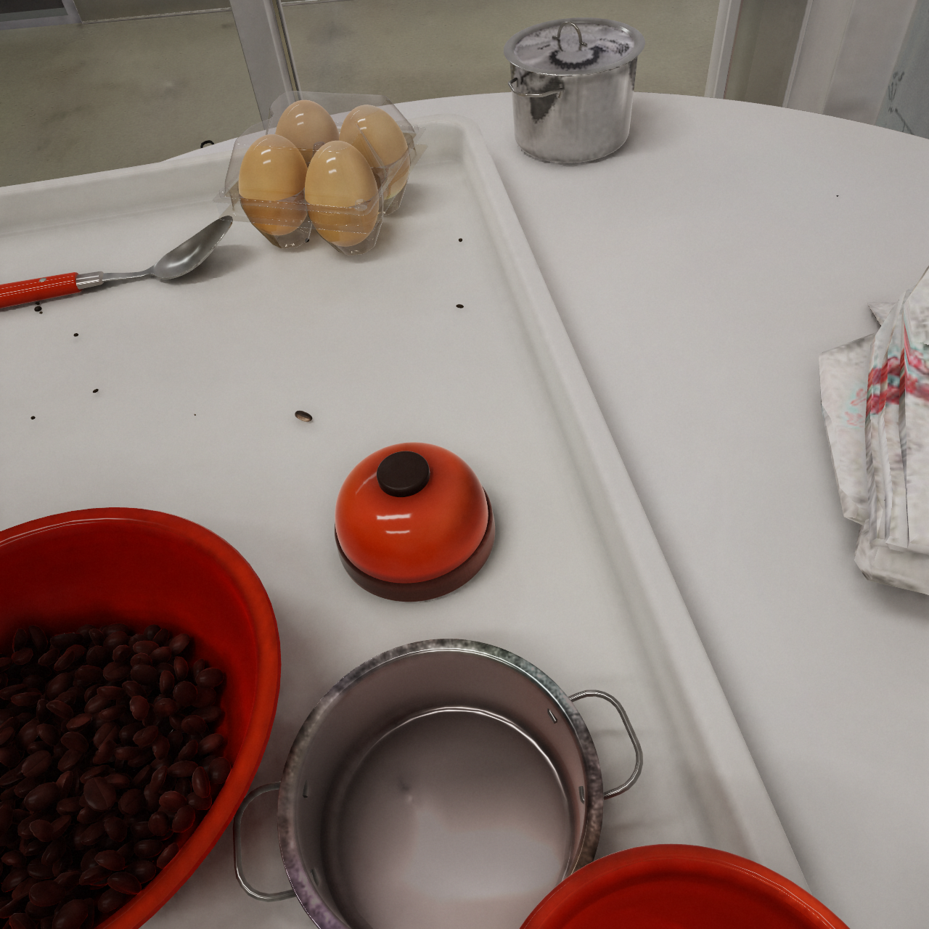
Q1. the orange dome, width
Report lengths in centimetres. No need to be exact.
A1. 7 cm

Q2. Estimate the camera's range to the orange dome. Report lengths in centimetres. No need to be exact.
A2. 30 cm

Q3. Tell me how far it is between the spoon at <9, 295> and the steel pot at <573, 103>. Report lengths in centimetres. No need to be exact.
A3. 39 cm

